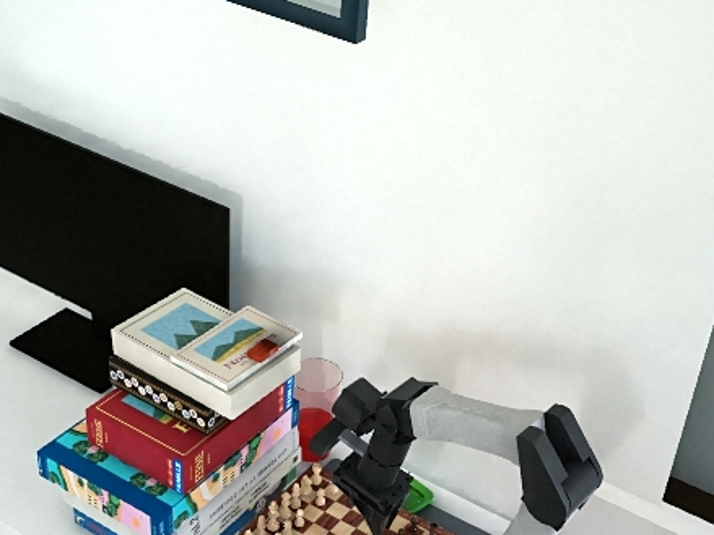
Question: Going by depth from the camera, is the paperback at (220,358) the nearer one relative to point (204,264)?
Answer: yes

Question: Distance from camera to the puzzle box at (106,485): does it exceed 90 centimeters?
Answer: yes

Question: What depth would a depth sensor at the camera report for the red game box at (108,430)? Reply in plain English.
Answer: In this image, the depth of the red game box at (108,430) is roughly 170 centimeters.

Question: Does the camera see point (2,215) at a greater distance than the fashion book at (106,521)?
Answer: yes

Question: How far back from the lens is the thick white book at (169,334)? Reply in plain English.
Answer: Judging by eye, the thick white book at (169,334) is 173 centimeters from the camera.

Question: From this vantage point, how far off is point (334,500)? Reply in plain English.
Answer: From the lens, point (334,500) is about 186 centimeters away.

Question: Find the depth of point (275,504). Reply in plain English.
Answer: The distance between the lens and point (275,504) is 178 centimeters.

